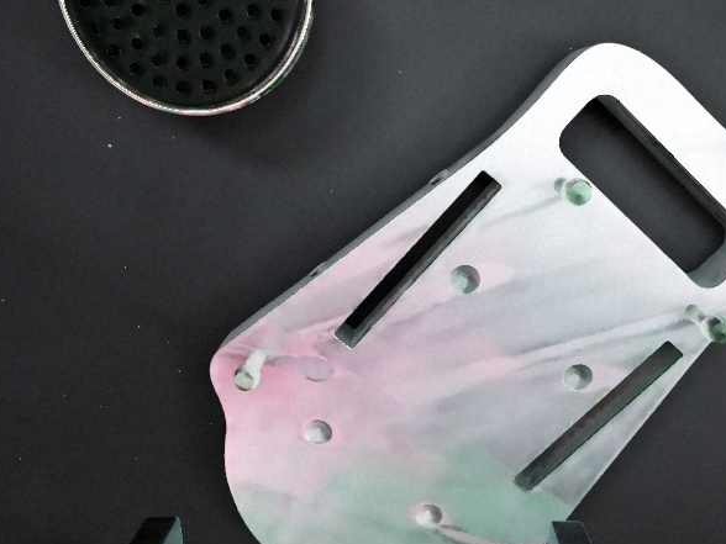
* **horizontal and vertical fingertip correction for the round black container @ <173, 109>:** left: 7.3 cm, up: 10.1 cm
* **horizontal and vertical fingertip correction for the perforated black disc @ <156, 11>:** left: 7.7 cm, up: 13.4 cm
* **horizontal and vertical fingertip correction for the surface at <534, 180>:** right: 6.5 cm, up: 7.3 cm
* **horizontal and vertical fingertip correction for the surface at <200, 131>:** left: 7.5 cm, up: 9.2 cm
